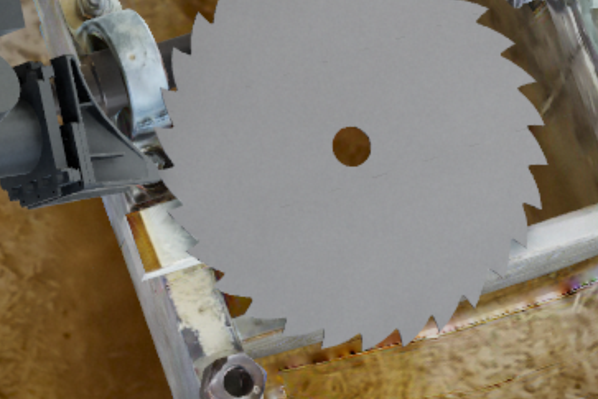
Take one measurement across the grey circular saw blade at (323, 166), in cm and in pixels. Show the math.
Physical size ≈ 29.6 cm
Endpoints: (199, 261), (498, 33)
Apparent size = √((498 − 199)² + (261 − 33)²) = 376 px
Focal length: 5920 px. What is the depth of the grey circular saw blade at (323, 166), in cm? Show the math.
Distance from the camera = focal length × physical size / apparent size = 5920 × 29.6 / 376 = 466.0 cm
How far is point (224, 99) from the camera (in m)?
4.412
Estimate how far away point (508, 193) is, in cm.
445.8
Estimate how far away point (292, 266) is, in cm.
440.8
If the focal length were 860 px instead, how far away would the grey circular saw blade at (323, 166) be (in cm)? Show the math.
Distance from the camera = focal length × physical size / apparent size = 860 × 29.6 / 376 = 67.7 cm
